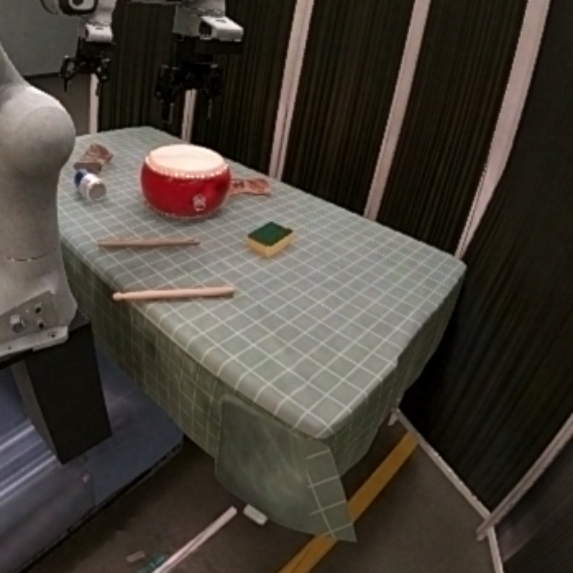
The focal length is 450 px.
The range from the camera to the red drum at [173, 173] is 1.017 m.
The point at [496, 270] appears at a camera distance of 1.058 m.
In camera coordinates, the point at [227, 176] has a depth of 1.108 m.
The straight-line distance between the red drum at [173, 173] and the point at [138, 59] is 1.068 m.
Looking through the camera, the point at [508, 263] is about 1.022 m away.
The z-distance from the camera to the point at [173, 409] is 0.861 m.
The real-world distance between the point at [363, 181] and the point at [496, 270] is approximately 0.671 m.
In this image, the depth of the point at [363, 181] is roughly 1.569 m.
